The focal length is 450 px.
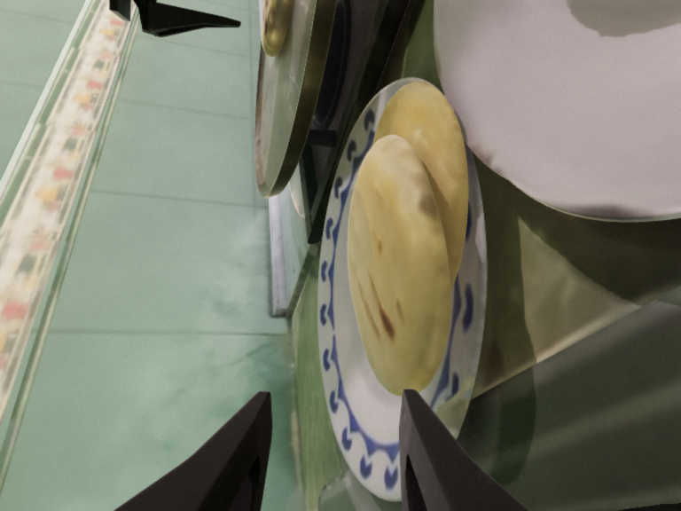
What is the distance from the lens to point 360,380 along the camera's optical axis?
0.28 meters

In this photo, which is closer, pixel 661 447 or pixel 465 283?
pixel 661 447

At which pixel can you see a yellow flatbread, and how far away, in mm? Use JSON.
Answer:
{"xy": [396, 337], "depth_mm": 155}

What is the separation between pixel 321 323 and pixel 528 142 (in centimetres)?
23.9

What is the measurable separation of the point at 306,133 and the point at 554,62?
20.2cm

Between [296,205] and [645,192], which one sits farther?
[296,205]

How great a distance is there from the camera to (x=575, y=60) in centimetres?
12.7

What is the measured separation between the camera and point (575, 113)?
12.0 cm

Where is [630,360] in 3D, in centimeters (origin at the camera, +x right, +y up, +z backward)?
(7.3, -2.6, -11.3)

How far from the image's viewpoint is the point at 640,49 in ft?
0.36

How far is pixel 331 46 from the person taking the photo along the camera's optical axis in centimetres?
38.8

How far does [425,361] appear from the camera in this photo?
0.478 feet

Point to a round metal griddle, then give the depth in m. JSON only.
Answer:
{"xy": [279, 75], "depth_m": 0.419}

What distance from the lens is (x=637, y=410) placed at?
0.363 feet

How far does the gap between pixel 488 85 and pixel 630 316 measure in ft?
0.29

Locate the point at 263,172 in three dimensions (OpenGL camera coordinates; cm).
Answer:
(-8.1, 8.7, -47.7)

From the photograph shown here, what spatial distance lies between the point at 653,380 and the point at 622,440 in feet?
0.06

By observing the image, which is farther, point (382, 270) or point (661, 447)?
point (382, 270)

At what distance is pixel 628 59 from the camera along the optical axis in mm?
111
